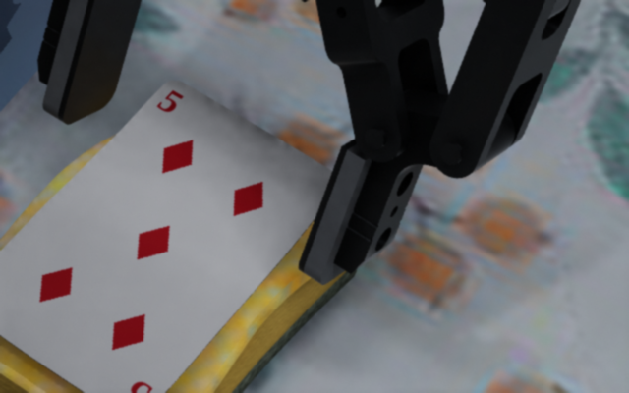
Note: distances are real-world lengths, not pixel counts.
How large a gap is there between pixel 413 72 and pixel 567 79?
130 mm

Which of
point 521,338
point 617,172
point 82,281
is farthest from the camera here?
point 617,172

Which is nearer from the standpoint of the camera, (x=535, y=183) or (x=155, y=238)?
(x=155, y=238)

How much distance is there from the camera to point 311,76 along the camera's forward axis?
1.989ft

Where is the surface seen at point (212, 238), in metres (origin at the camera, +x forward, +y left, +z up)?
(0.523, 0.025, -0.010)

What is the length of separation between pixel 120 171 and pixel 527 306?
113 millimetres

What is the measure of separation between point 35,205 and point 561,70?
16.8 cm

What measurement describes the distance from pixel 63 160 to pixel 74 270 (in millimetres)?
69

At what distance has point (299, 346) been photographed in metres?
0.547

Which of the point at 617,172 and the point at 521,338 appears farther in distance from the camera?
the point at 617,172

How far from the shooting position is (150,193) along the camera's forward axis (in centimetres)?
53.0

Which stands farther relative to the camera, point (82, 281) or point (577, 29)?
point (577, 29)

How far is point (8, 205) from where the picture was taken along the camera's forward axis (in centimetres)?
56.8

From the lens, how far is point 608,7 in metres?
0.633

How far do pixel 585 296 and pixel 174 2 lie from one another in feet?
0.490

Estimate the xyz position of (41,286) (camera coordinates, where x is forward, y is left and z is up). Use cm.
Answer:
(51.4, 6.5, -2.2)

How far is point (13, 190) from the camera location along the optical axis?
0.571m

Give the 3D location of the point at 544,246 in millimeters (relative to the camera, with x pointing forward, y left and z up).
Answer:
(574, -62, -13)

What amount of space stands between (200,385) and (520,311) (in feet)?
0.319

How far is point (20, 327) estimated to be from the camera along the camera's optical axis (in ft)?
1.664

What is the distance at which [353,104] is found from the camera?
1.578 ft

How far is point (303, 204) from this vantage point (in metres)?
0.529

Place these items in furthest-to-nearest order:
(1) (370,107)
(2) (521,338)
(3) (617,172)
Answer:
(3) (617,172), (2) (521,338), (1) (370,107)
